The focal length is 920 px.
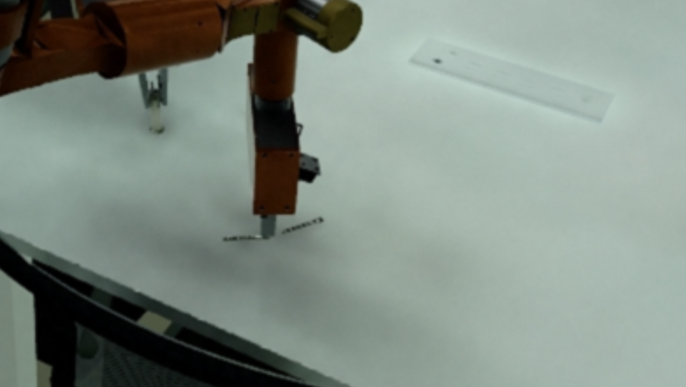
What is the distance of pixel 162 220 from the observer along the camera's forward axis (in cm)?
108.1

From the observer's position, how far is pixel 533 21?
147.2 cm

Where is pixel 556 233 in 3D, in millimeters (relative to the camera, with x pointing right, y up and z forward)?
(256, -47, 1099)

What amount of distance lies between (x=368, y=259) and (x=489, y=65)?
0.449 meters

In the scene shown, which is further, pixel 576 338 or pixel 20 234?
pixel 20 234

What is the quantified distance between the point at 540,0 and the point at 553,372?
0.779 m

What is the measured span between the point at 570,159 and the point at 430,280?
1.001 feet

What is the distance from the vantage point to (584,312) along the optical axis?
3.300ft

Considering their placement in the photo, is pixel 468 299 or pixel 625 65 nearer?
pixel 468 299

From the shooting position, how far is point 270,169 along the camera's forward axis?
898 mm

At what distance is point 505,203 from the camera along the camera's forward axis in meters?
1.136

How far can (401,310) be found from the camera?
0.995 metres

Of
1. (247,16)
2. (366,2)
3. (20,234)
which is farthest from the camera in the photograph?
(366,2)

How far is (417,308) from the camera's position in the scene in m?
0.998

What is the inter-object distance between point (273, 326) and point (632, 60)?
75.3cm

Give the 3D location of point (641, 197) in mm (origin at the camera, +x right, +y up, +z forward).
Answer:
(376, -6, 1156)

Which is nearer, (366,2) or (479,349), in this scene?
(479,349)

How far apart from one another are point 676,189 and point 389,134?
0.375 meters

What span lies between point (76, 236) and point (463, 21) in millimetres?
719

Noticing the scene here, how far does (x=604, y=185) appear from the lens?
1171 millimetres

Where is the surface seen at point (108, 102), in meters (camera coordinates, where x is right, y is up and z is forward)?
(-0.320, 0.123, 1.250)

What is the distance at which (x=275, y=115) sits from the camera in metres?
0.929

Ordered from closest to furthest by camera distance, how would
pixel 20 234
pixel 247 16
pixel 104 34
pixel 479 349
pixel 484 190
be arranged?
pixel 104 34
pixel 247 16
pixel 479 349
pixel 20 234
pixel 484 190
